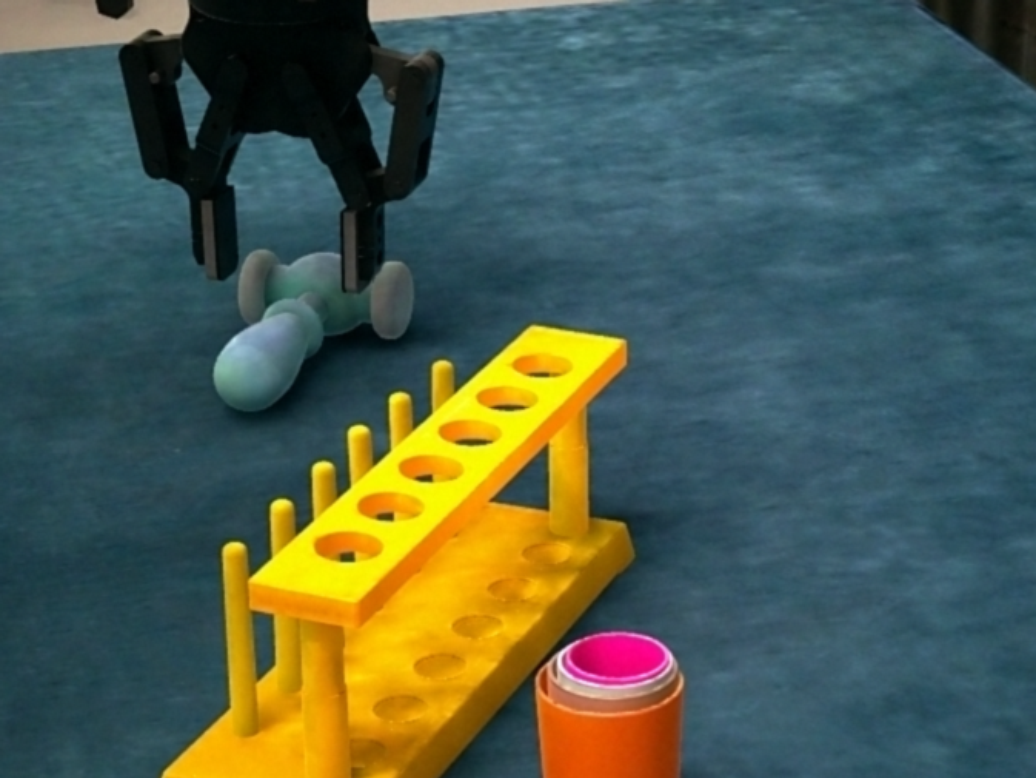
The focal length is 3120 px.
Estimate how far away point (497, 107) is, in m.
1.708
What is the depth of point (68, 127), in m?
1.681
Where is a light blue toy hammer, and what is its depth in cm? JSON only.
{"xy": [280, 308], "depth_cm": 134.3}
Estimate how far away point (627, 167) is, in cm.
160.9
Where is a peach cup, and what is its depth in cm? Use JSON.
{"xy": [667, 690], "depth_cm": 95.2}
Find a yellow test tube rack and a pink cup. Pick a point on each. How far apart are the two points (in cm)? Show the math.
Yellow test tube rack: at (374, 744), depth ≈ 101.3 cm
Pink cup: at (584, 658), depth ≈ 97.2 cm
Gap across the image ≈ 7.5 cm
Depth gap = 101.3 - 97.2 = 4.1 cm
Straight-line distance = √(gap across the image² + depth gap²) = √(7.5² + 4.1²) = 8.5 cm
